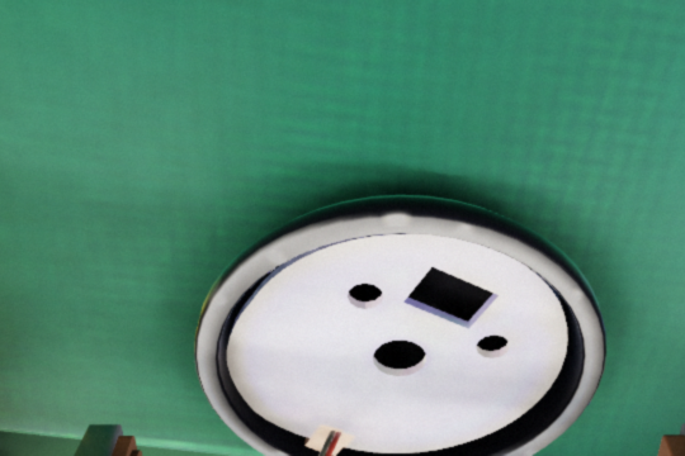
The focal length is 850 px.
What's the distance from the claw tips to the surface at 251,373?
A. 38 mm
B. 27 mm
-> B
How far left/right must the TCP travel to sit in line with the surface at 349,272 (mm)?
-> Left by 8 mm.
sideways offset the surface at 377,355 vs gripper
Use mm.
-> Left by 3 mm.
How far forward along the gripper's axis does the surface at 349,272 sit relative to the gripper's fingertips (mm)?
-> 8 mm.
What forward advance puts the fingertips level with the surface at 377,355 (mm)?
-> 18 mm.
